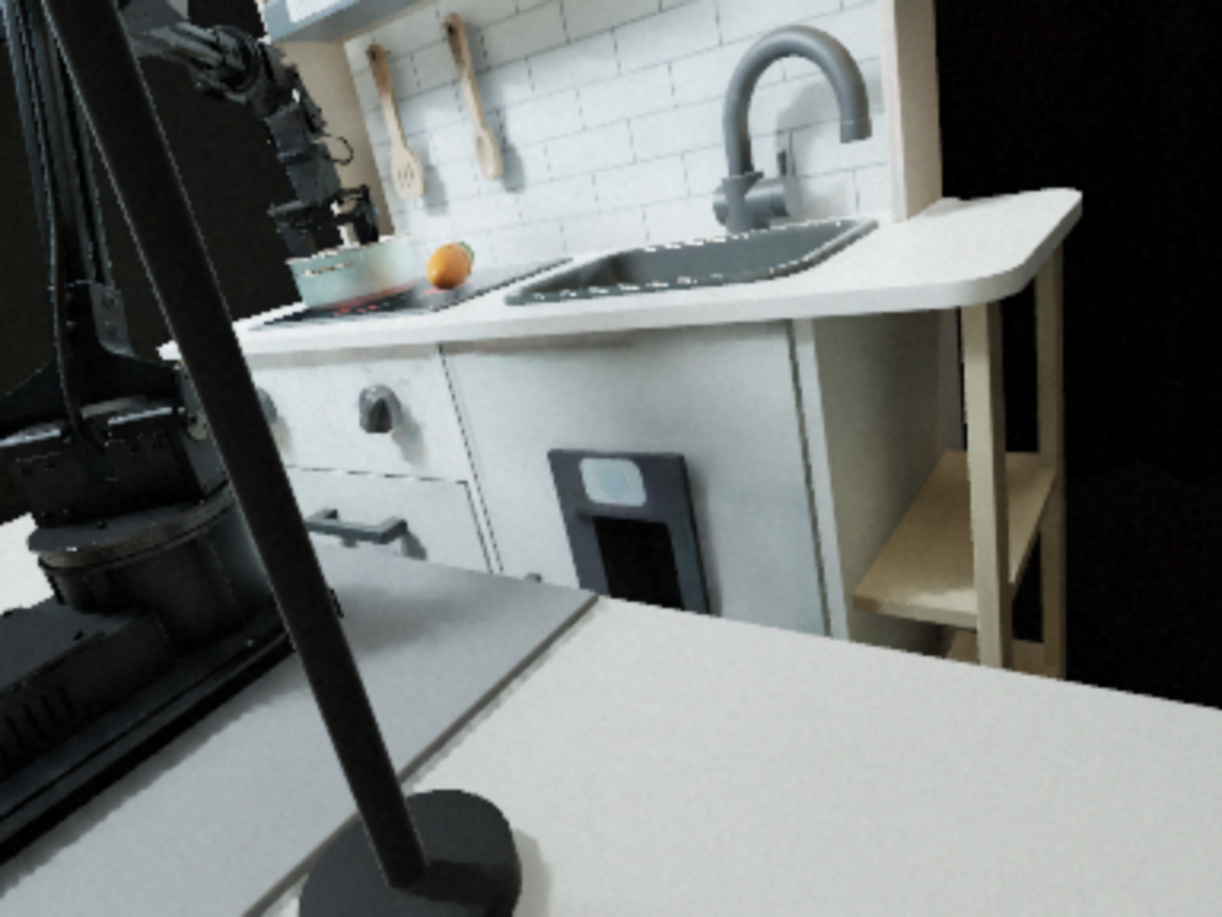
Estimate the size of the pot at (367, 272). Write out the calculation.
Real size ≈ 10.8 cm
Edges: (299, 286), (413, 261)
Size in pixels = √((413 − 299)² + (286 − 261)²) = 117 px
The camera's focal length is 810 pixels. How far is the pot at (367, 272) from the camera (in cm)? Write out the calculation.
Depth = focal length × real size ÷ size in pixels = 810 × 10.8 ÷ 117 = 74.8 cm
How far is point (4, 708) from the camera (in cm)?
33.2
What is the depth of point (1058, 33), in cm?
110.1
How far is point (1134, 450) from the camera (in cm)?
129.6
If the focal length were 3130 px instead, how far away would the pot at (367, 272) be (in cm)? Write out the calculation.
Depth = focal length × real size ÷ size in pixels = 3130 × 10.8 ÷ 117 = 288.9 cm
